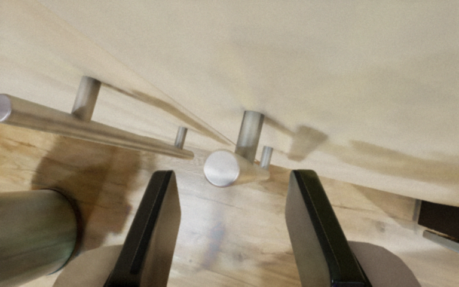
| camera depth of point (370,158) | 0.157 m |
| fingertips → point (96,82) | 0.099 m |
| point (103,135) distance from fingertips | 0.096 m |
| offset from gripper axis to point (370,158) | 0.090 m to the right, 0.030 m down |
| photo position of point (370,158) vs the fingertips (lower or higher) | higher |
